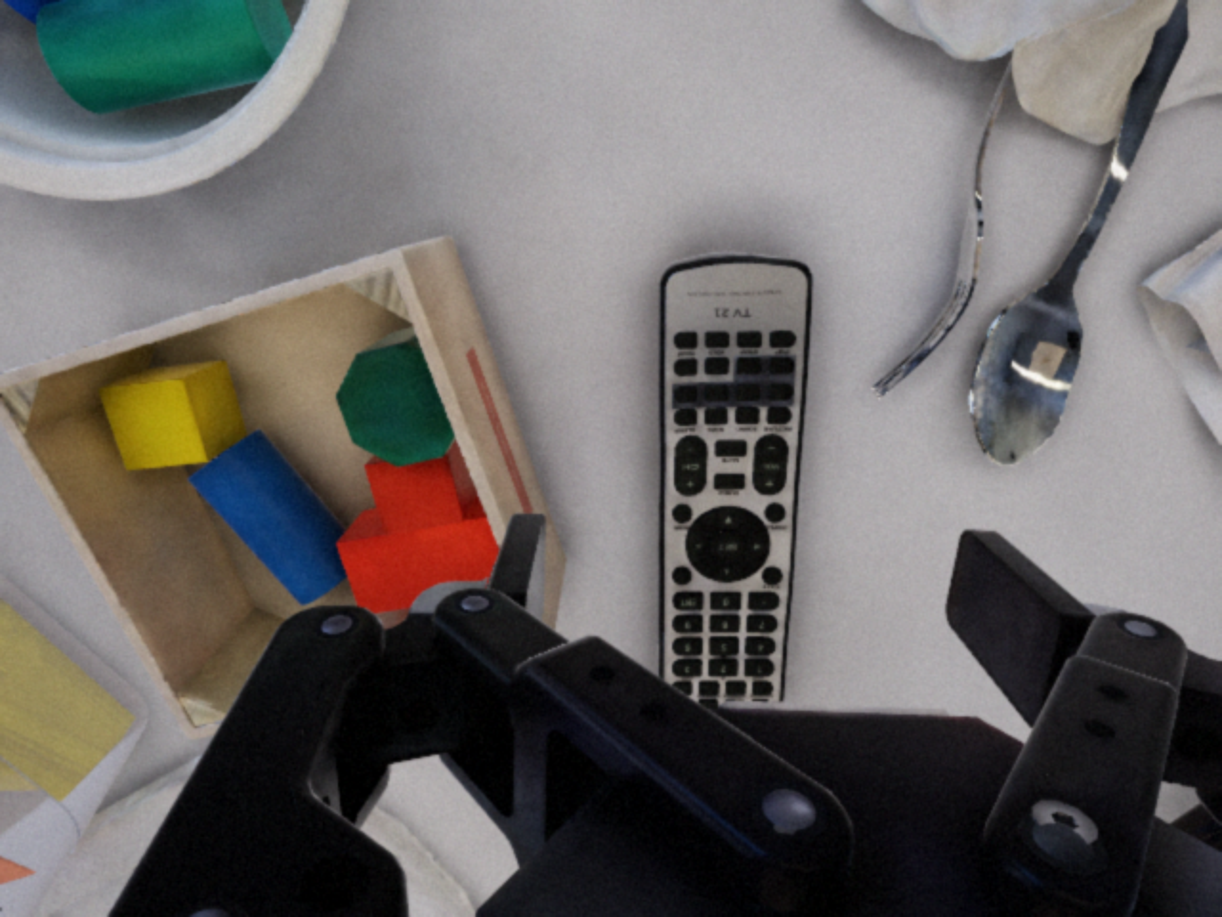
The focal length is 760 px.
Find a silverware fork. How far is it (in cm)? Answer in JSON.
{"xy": [946, 321], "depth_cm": 25.5}
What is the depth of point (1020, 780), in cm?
7.5
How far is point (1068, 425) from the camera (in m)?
0.28
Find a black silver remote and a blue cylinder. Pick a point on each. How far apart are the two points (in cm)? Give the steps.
Black silver remote: pixel (726, 335), depth ≈ 24.6 cm
Blue cylinder: pixel (279, 514), depth ≈ 26.3 cm
Offset across the image ≈ 16.4 cm
Depth offset = 26.3 − 24.6 = 1.7 cm
Straight-line distance = √(offset across the image² + depth offset²) = √(16.4² + 1.7²) = 16.5 cm
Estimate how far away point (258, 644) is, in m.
0.29
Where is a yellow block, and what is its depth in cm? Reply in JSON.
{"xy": [188, 405], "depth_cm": 24.8}
